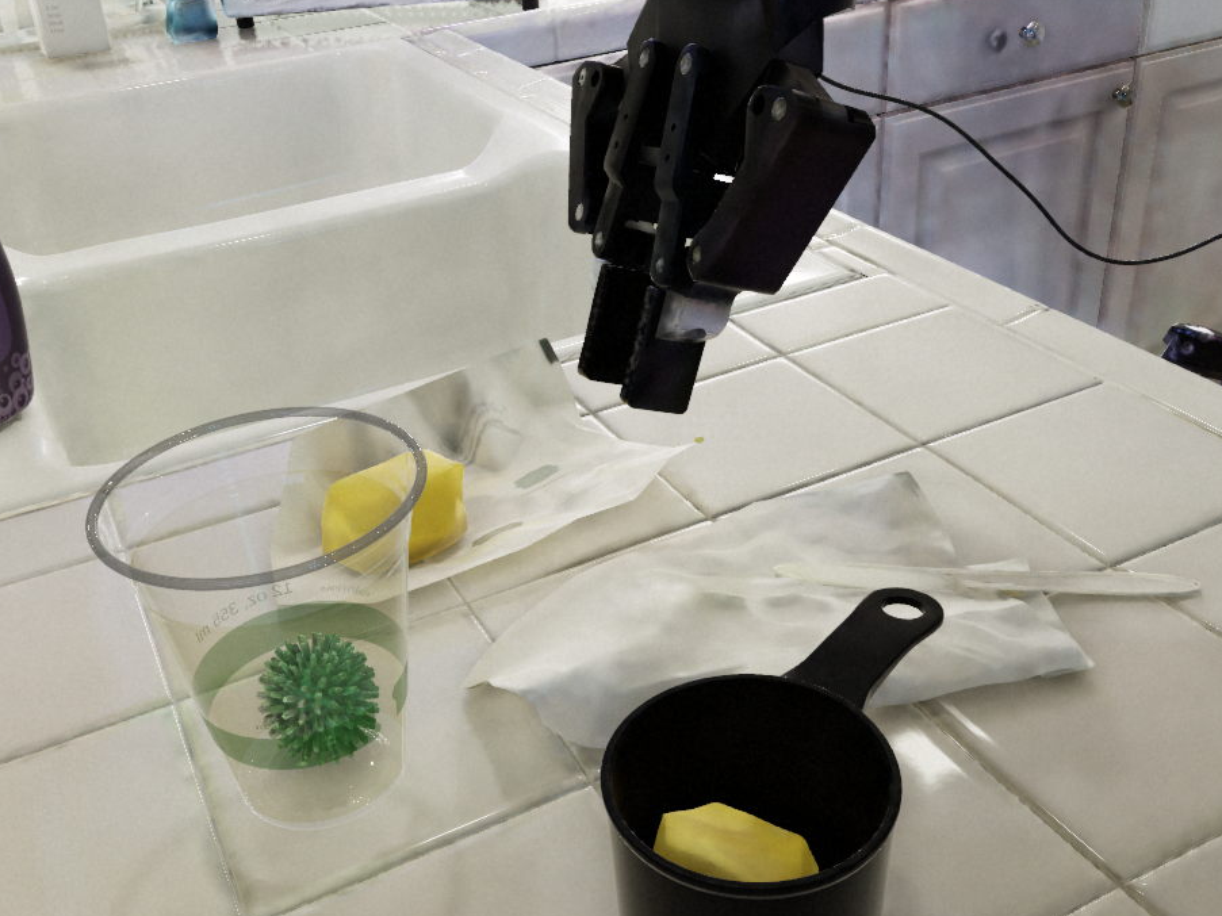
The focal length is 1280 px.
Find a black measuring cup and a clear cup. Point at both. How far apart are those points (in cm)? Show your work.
Black measuring cup: at (774, 743), depth ≈ 36.1 cm
Clear cup: at (188, 541), depth ≈ 39.7 cm
Difference in the image plane ≈ 18.5 cm
Depth difference = 39.7 - 36.1 = 3.6 cm
Distance = sqrt(difference in the image plane^2 + depth difference^2) = sqrt(18.5^2 + 3.6^2) = 18.8 cm
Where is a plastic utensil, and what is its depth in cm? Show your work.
Pixel: (872, 579)
Opposite edges: (775, 573), (1201, 588)
Size in pixels = sqrt((1201 - 775)^2 + (588 - 573)^2) = 426 px
Real size ≈ 15.6 cm
Depth = focal length * real size / size in pixels = 1280 * 15.6 / 426 = 46.9 cm
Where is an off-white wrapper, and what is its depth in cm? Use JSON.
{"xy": [514, 498], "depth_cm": 55.5}
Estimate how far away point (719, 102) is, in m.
0.363
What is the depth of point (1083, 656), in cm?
43.3
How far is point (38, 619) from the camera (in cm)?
50.4
